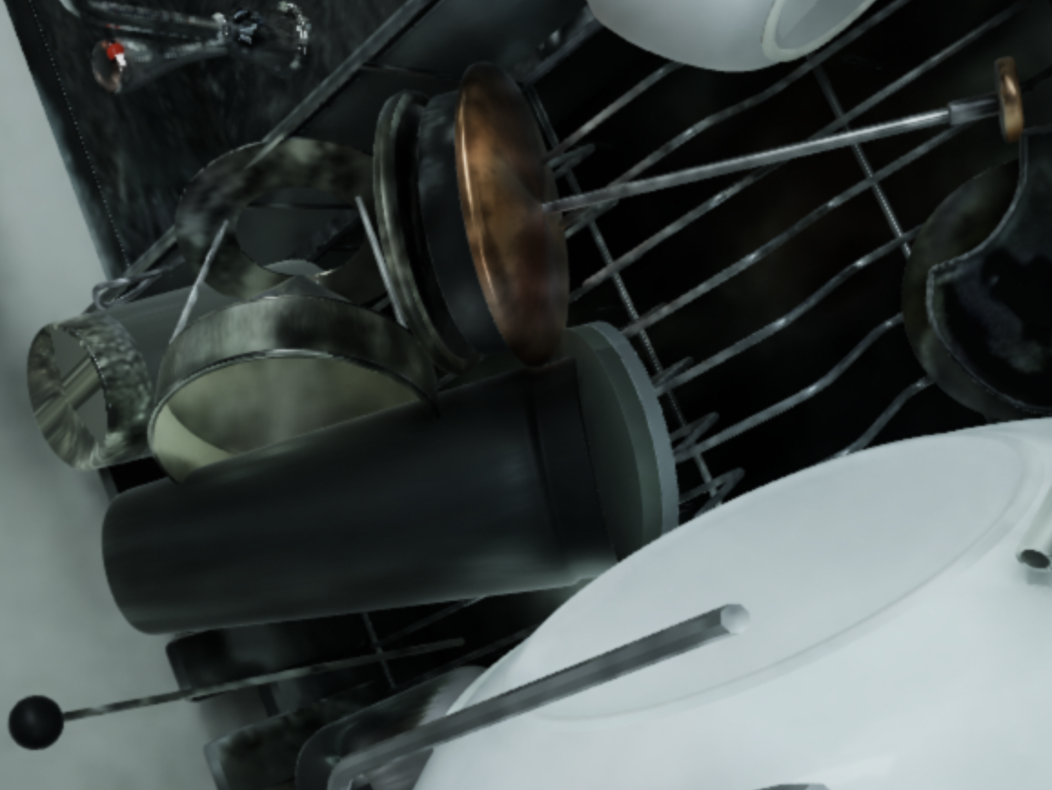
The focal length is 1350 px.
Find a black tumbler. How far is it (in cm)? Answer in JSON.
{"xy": [601, 445], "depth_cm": 46.4}
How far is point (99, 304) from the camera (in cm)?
55.2
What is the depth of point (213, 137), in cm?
74.1
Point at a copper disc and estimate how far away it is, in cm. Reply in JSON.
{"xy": [492, 222], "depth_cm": 41.9}
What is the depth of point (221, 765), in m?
0.56
